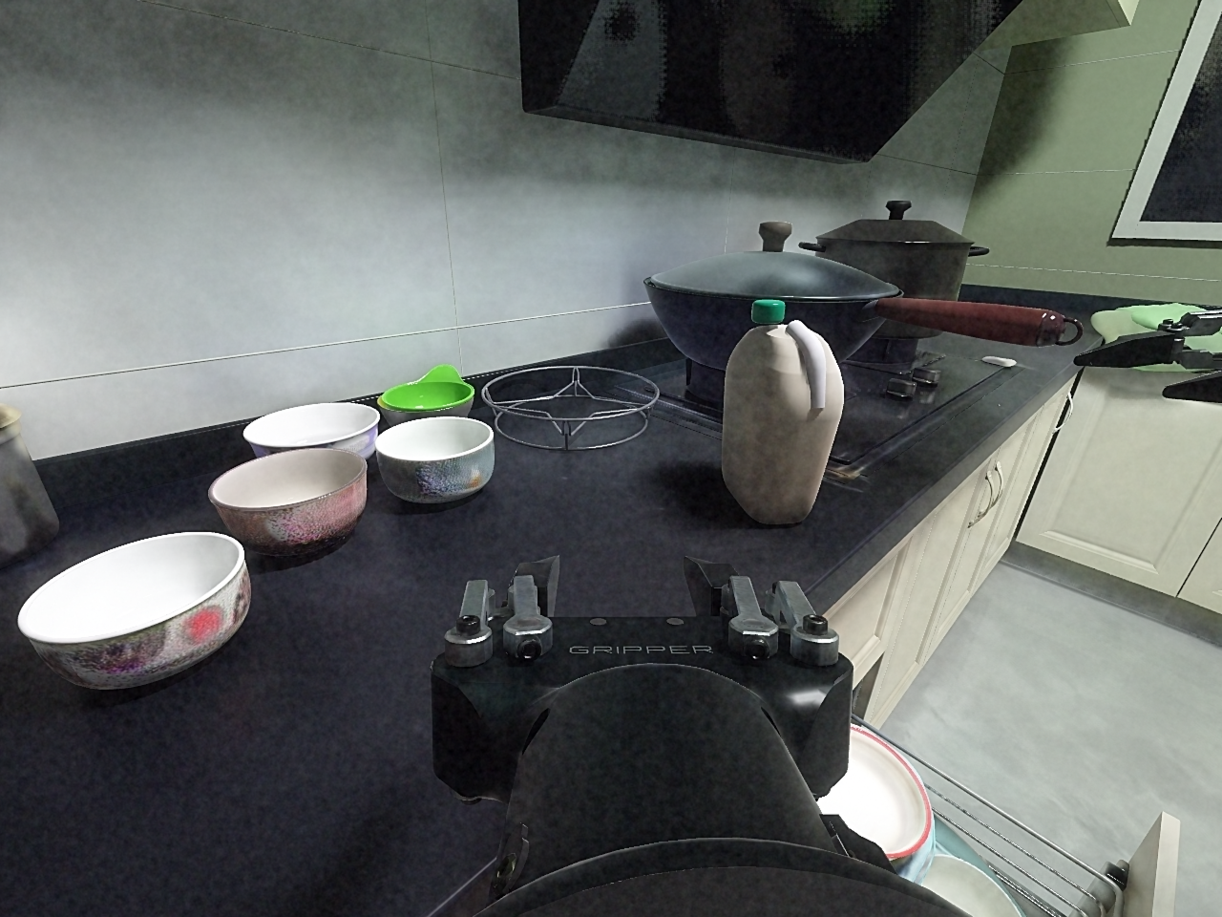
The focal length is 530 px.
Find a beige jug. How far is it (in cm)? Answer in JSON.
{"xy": [785, 438], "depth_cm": 44.3}
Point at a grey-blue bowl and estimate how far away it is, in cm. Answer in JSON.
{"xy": [424, 450], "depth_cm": 57.7}
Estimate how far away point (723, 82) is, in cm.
75.7
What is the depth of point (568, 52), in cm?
60.7
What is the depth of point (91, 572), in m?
0.341
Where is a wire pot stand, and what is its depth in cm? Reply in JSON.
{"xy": [645, 406], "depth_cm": 65.8}
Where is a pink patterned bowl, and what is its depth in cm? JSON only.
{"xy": [328, 483], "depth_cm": 49.3}
